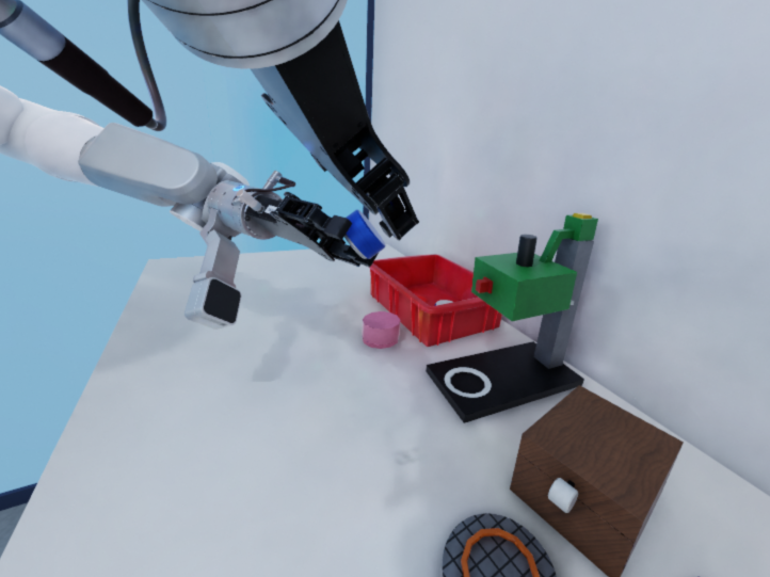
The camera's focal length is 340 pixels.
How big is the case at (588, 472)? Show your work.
True size ≈ 12.7 cm
Edge pixels: (557, 531), (623, 409)
Size in the image = √((623 - 557)² + (531 - 409)²) = 139 px
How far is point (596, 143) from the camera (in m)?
0.462
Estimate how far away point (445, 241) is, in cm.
80.6
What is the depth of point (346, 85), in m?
0.129
